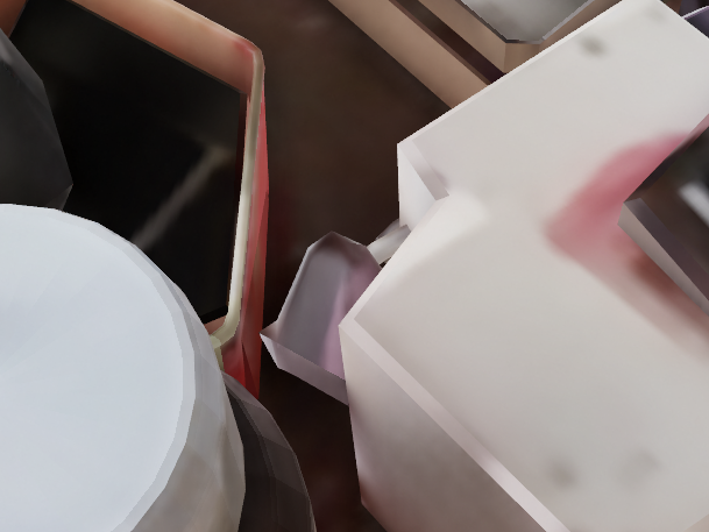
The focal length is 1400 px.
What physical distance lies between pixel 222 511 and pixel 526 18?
14.1 cm

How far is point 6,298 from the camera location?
0.399ft

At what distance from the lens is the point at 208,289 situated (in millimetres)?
202

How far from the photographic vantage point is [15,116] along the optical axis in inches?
7.89

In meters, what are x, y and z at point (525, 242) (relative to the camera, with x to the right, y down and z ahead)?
(0.021, -0.003, 0.170)

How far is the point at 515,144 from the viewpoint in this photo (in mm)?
179

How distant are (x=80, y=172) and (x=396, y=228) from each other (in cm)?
4.9

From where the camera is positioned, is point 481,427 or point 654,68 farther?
point 654,68

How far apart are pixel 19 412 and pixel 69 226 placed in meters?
0.018

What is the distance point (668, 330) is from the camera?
16.2 centimetres

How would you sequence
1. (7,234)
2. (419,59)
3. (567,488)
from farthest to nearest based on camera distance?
(419,59)
(567,488)
(7,234)

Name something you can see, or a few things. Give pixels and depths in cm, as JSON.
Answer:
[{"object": "white block", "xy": [676, 291], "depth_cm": 16.5}]

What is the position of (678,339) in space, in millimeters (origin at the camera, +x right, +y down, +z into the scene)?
(38, 8, 161)

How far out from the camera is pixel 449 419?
0.509 feet

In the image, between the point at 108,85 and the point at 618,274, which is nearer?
the point at 618,274

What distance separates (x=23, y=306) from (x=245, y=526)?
0.036 meters

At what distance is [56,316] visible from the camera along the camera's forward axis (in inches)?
4.75

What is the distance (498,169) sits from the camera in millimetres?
176
